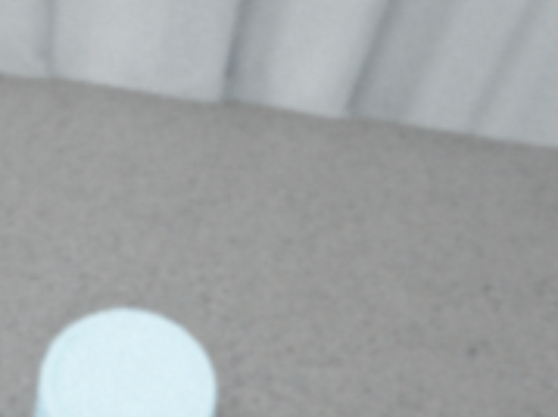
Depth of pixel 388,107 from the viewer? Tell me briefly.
19.8 inches from the camera.
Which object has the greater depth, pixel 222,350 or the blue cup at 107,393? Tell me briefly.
Pixel 222,350, by depth.
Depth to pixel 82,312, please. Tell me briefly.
Around 10.0 inches.
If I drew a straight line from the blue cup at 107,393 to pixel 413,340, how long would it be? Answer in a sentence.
It comes to 7.9 inches.
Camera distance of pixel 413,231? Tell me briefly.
Around 15.2 inches.
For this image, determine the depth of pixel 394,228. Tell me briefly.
Somewhere near 15.1 inches.
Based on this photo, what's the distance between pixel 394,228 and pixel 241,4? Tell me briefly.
Around 8.5 inches, point to point.
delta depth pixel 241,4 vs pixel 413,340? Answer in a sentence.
I'd say 5.3 inches.
